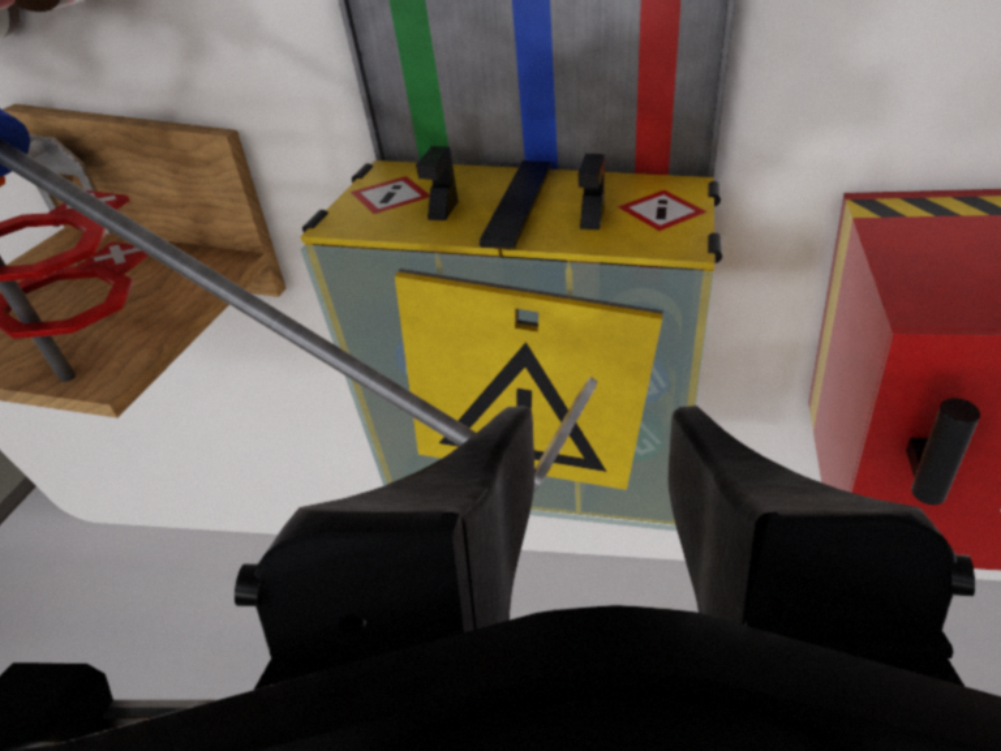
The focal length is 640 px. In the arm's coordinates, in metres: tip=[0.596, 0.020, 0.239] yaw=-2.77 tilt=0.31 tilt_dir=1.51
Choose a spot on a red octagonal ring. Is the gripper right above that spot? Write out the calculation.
Red octagonal ring: at (94, 230)
Going straight down, the gripper lands at: (655, 132)
Error right in the picture: about -0.222 m
Error up in the picture: about -0.019 m
Picture right, in the arm's axes = (cos(yaw), sin(yaw)) = (cos(-2.77), sin(-2.77)) = (-0.932, -0.363)
Picture up, in the arm's axes = (-sin(yaw), cos(yaw)) = (0.363, -0.932)
Move = error right * picture right + error up * picture up = -0.222 * (-0.932, -0.363) + (-0.019) * (0.363, -0.932) = (0.200, 0.098) m
Target = tip + move = (0.596, 0.020) + (0.200, 0.098) = (0.796, 0.118) m
Distance to move = sqrt(0.200^2 + 0.098^2) = 0.223 m
Lined up (within 0.02 m)? 0.223 >= 0.02, so no
